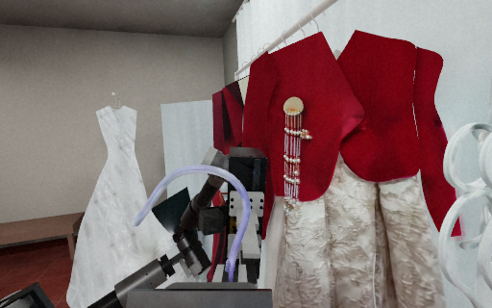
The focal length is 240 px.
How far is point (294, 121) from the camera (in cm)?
61.8
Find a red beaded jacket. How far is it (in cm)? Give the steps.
Position in the image: (288, 110)
Edges: (242, 137), (443, 128)
Size in the image = √((443 - 242)² + (137 - 128)²) = 201 px
Real size ≈ 51.6 cm
Distance = focal length × real size / size in the image = 240 × 51.6 / 201 = 61.6 cm
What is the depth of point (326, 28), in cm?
112.7
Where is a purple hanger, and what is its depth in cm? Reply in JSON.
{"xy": [181, 170], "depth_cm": 12.3}
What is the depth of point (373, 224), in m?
0.598
